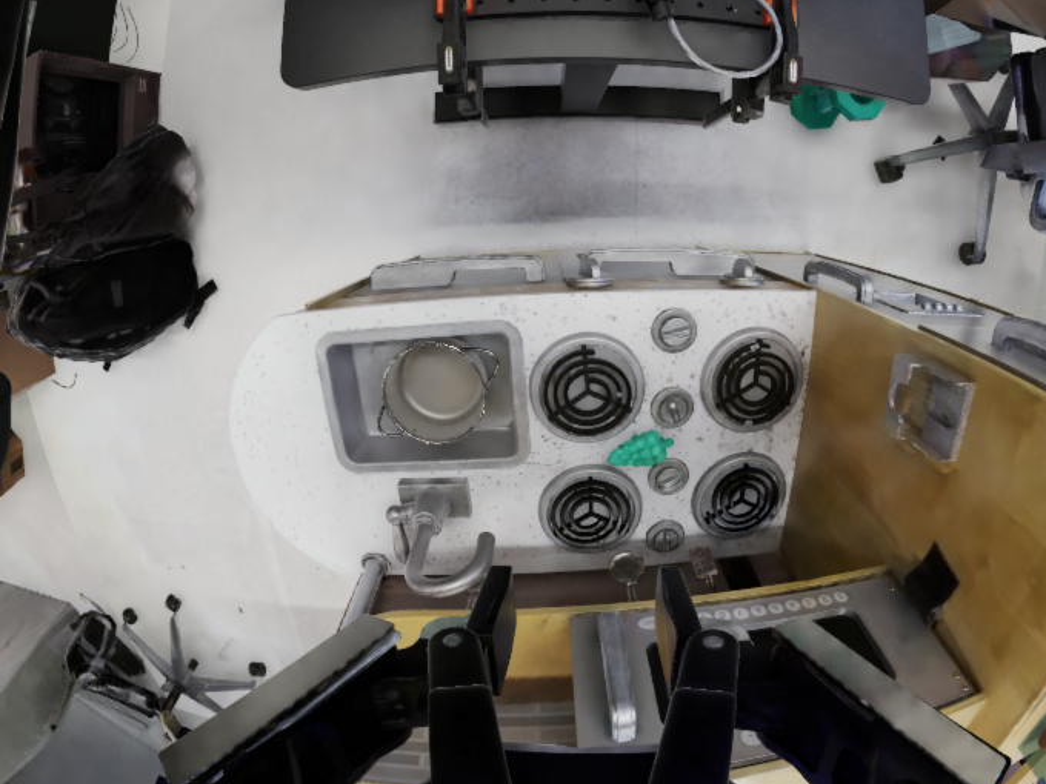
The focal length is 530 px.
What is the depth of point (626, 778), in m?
0.070
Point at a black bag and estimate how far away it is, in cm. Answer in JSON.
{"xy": [129, 214], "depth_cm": 71.6}
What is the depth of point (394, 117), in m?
0.955
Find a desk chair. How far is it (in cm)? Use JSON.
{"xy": [136, 723], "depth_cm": 100.8}
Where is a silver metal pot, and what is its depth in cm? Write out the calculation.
Location: (443, 397)
Edges: (384, 376), (486, 408)
Size in pixels = √((486 - 384)² + (408 - 376)²) = 107 px
Real size ≈ 13.1 cm
Distance = focal length × real size / size in pixels = 530 × 13.1 / 107 = 64.9 cm
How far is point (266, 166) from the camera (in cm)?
95.8
